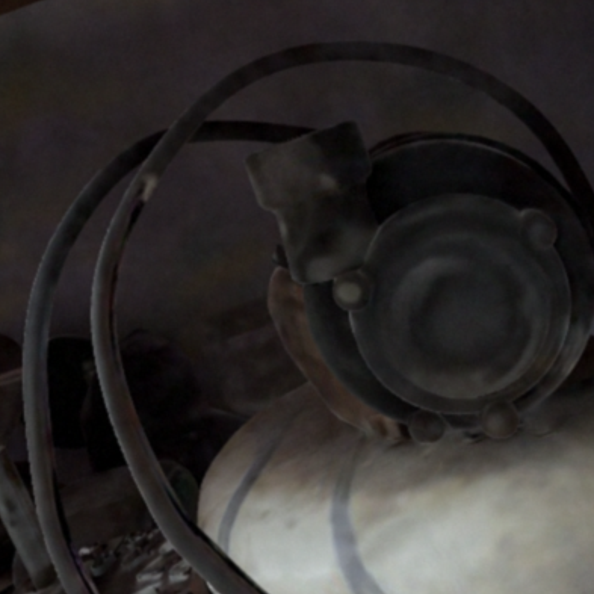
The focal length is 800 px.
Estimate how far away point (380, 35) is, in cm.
67.6
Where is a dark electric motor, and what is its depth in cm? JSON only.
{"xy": [437, 316], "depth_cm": 33.4}
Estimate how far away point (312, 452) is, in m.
0.467
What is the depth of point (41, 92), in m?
0.717
